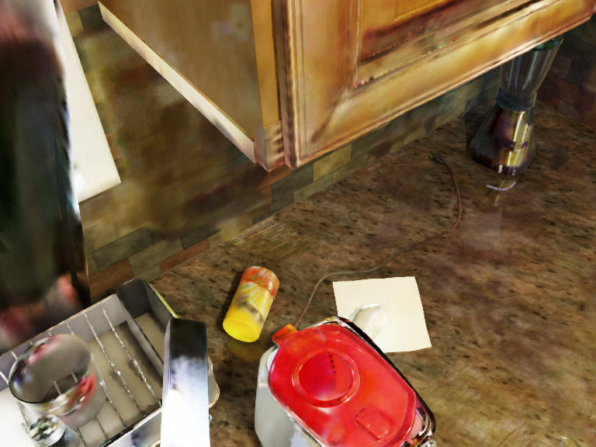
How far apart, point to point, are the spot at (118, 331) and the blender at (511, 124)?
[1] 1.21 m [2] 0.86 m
[2] 0.86 m
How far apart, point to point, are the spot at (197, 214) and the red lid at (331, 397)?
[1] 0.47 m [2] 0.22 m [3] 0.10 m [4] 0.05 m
[1] 0.47 m
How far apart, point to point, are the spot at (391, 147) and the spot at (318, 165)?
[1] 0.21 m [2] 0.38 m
[1] 0.21 m
